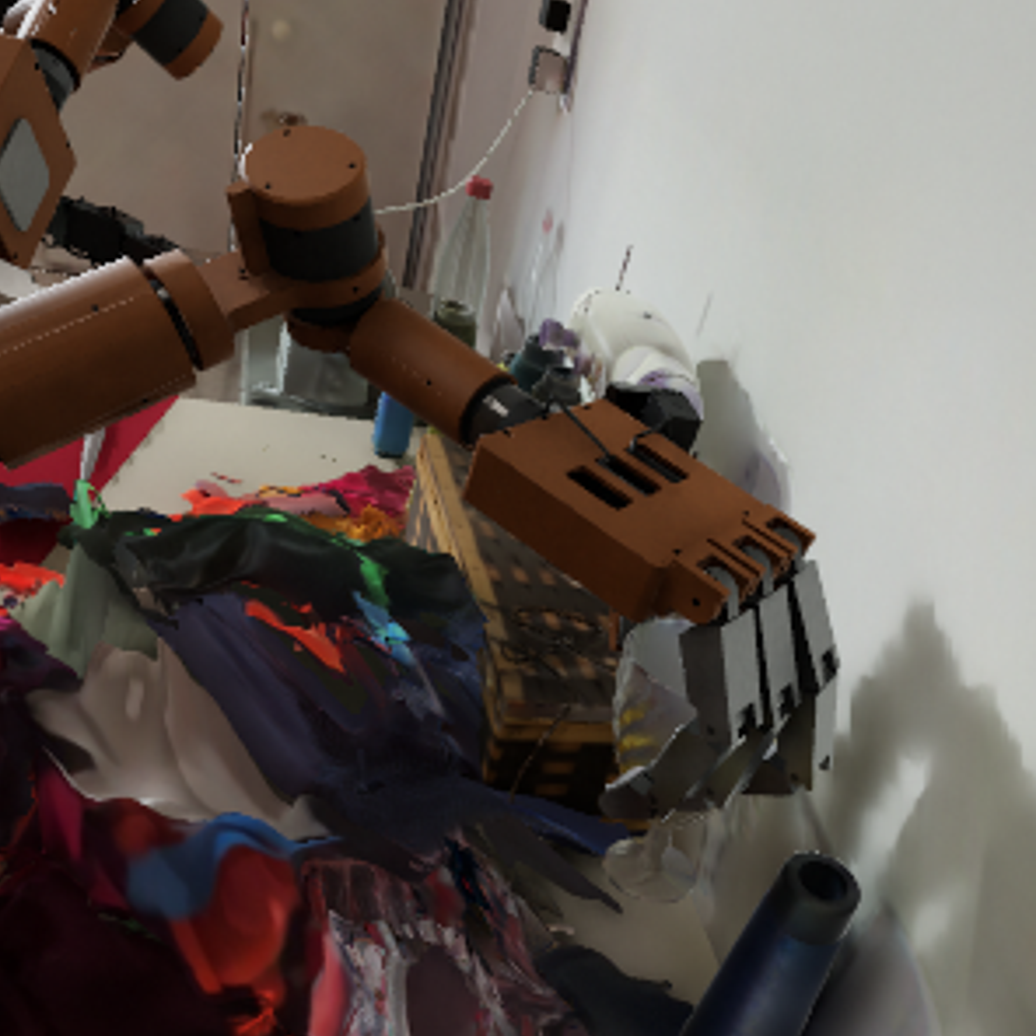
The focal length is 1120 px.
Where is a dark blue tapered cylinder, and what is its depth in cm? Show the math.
Position in the image: (733, 1020)
Opposite edges: (724, 961), (811, 1005)
Size in pixels = √((811 − 724)² + (1005 − 961)²) = 97 px
True size ≈ 5.7 cm
Distance from the camera = focal length × true size ÷ size in pixels = 1120 × 5.7 ÷ 97 = 65.8 cm
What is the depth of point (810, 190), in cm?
79.4
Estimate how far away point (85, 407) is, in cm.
56.9
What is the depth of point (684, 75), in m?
1.031
